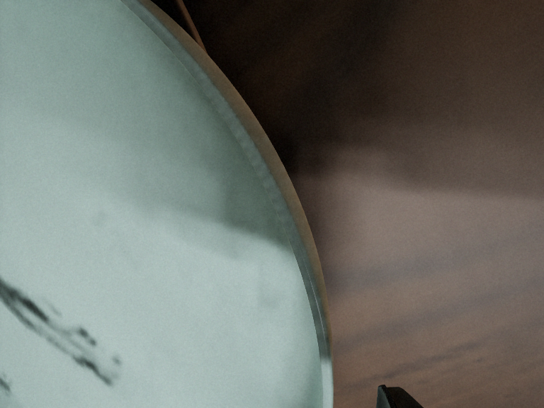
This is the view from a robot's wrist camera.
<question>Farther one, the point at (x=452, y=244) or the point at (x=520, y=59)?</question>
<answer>the point at (x=452, y=244)</answer>
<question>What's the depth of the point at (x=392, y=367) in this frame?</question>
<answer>0.160 metres</answer>
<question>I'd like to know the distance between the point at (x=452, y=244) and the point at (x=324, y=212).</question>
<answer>0.035 metres</answer>
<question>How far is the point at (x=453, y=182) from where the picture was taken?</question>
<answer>0.134 metres</answer>
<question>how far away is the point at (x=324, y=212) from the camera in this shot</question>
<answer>0.147 metres</answer>
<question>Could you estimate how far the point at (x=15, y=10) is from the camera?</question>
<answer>0.127 metres</answer>
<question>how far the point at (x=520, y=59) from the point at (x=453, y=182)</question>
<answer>0.032 metres</answer>
